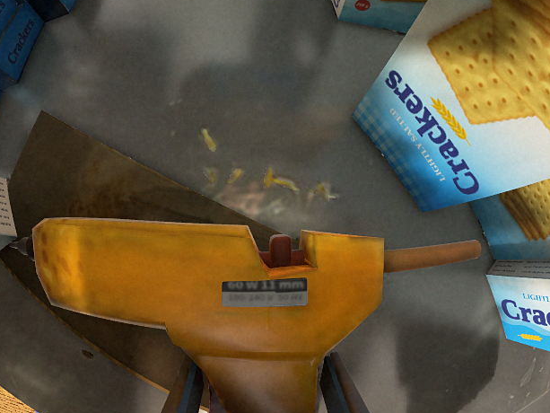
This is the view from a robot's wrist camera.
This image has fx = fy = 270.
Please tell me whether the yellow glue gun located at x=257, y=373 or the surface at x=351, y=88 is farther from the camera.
The surface at x=351, y=88.
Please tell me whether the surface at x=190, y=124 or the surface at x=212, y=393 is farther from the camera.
The surface at x=190, y=124.
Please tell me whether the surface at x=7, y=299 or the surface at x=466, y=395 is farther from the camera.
The surface at x=466, y=395.
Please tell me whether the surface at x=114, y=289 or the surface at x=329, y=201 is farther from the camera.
The surface at x=329, y=201.
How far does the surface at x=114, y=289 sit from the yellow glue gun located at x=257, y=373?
0.063 metres.
